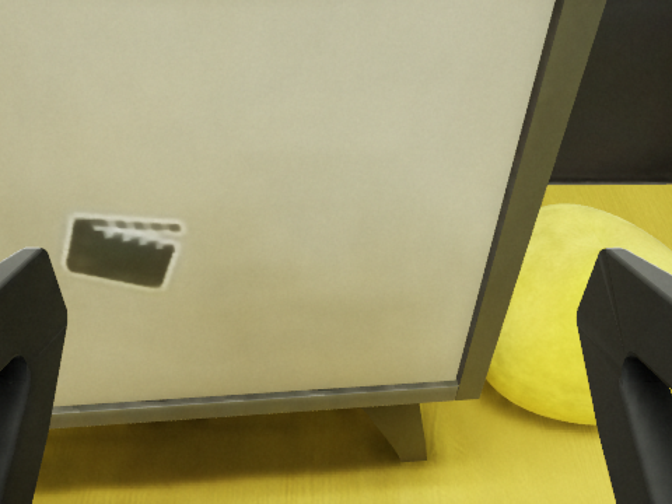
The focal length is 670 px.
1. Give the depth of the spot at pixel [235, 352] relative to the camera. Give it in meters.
approximately 0.353 metres
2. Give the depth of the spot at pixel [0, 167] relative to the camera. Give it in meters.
approximately 0.255 metres
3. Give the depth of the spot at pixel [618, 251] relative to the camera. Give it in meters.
approximately 0.091 metres
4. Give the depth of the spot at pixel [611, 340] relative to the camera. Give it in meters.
approximately 0.090 metres
